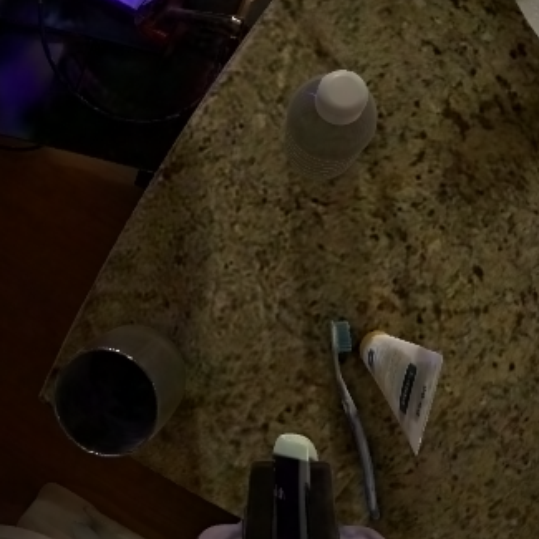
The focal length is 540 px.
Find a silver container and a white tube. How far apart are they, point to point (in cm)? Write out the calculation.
Silver container: at (93, 408), depth: about 41.7 cm
White tube: at (393, 365), depth: about 35.9 cm
Difference in the image plane: about 23.3 cm
Depth difference = 41.7 - 35.9 = 5.8 cm
Straight-line distance = sqrt(difference in the image plane^2 + depth difference^2) = sqrt(23.3^2 + 5.8^2) = 24.0 cm
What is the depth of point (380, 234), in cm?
44.0
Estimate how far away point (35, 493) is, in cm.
139.0
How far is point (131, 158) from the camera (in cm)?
53.2
